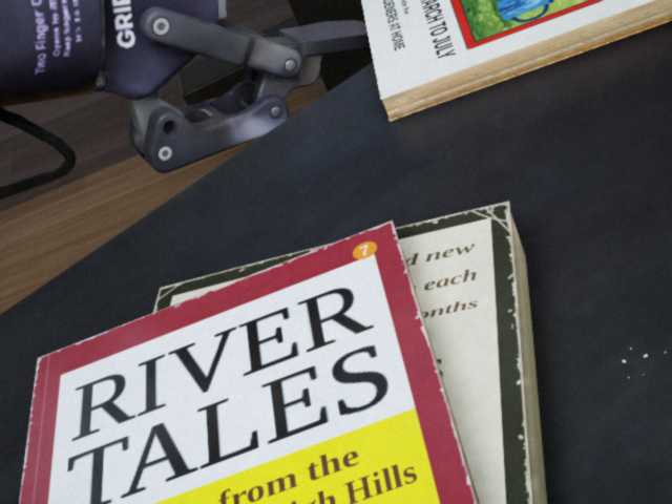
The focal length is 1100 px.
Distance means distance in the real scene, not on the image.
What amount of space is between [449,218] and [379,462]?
9.1cm

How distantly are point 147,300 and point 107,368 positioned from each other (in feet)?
0.240

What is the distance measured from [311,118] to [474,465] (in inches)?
7.96

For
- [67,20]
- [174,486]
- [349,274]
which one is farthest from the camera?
[67,20]

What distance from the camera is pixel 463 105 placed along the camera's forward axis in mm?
377

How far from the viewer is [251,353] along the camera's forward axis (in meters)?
0.269

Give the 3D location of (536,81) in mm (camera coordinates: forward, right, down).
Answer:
(372, 68, -58)

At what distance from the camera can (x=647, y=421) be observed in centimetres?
25.1

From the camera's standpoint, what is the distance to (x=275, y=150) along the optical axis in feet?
1.310

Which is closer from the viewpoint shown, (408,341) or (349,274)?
(408,341)

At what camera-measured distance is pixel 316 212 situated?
360 mm

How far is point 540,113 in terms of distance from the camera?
0.357 meters

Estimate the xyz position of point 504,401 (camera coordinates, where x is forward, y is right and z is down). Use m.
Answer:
(0.244, 0.037, 0.033)

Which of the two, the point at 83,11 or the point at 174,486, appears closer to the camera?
the point at 174,486

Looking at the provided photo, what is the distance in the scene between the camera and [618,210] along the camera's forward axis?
1.010 ft

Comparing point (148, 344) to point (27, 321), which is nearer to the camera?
point (148, 344)

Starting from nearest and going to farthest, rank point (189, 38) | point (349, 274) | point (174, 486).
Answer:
1. point (174, 486)
2. point (349, 274)
3. point (189, 38)

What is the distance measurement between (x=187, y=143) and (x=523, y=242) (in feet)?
0.512

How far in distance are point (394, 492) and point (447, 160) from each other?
0.521 ft

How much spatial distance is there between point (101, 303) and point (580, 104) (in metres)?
0.170

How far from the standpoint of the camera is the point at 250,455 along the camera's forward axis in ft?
0.797

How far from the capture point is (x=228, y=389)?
0.860 feet

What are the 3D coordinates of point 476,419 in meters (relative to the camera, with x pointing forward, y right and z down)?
(0.243, 0.031, 0.037)
